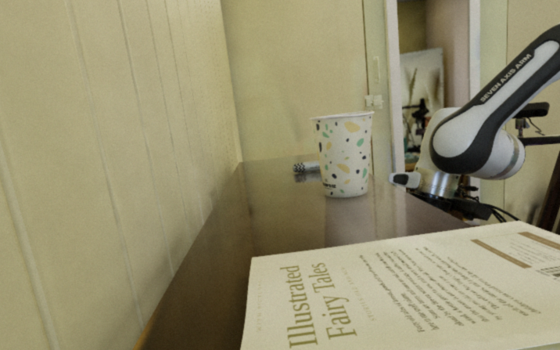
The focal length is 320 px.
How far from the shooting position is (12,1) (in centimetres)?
15.2

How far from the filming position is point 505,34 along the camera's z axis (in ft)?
4.382

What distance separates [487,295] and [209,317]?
0.499 feet

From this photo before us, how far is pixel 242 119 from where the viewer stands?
1.350 meters

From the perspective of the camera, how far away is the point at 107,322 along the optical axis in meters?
0.195

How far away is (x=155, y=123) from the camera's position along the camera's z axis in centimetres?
32.8

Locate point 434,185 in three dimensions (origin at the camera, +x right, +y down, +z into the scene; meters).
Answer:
(0.305, 0.020, 0.624)

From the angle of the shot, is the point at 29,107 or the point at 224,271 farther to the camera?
the point at 224,271

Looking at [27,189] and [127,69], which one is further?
[127,69]

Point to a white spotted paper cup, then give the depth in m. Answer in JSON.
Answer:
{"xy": [340, 146], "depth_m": 0.407}

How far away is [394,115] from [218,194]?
97.2cm

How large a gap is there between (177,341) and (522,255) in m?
0.202

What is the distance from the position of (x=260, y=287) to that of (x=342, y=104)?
1264 millimetres

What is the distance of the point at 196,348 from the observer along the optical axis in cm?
17.0

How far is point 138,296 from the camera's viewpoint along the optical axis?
0.788 feet

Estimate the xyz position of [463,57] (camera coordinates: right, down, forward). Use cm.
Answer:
(76.7, -49.0, 132.8)

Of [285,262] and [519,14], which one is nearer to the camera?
[285,262]

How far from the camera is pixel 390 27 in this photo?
128.5 cm
